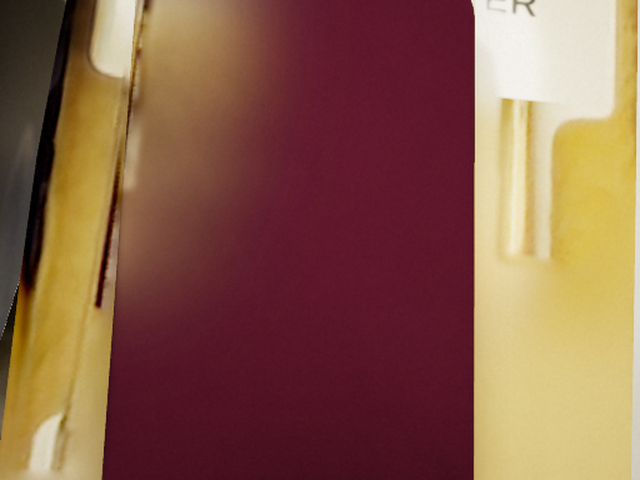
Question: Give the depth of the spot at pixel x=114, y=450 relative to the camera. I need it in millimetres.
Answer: Around 105 millimetres

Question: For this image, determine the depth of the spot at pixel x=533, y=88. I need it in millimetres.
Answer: Around 129 millimetres

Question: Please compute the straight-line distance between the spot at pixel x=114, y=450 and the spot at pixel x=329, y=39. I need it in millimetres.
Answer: Around 92 millimetres

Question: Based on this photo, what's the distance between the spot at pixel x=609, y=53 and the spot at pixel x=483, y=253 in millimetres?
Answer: Around 57 millimetres

